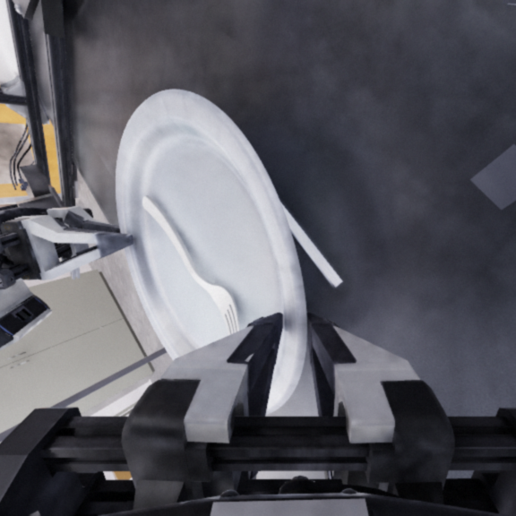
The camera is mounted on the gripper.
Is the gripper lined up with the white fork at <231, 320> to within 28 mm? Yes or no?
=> no
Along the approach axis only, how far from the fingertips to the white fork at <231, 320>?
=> about 4.6 cm
